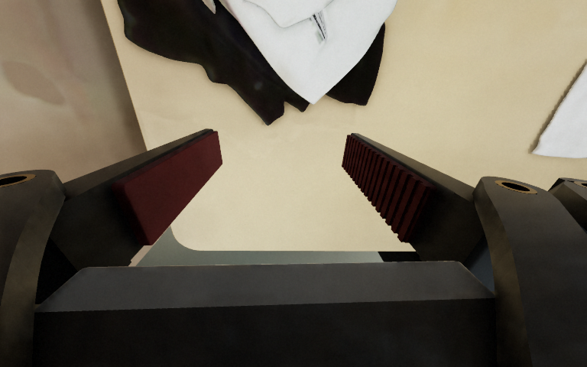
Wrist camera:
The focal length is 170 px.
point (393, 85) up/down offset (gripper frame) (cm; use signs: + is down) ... -4.2
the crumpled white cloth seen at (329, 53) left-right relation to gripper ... right
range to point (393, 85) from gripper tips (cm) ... 23.1
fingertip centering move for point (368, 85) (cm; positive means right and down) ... (11.6, -4.2)
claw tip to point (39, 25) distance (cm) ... 41.1
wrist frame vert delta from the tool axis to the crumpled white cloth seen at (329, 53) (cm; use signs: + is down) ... -6.7
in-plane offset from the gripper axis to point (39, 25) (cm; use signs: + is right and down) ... (-33.4, -11.5)
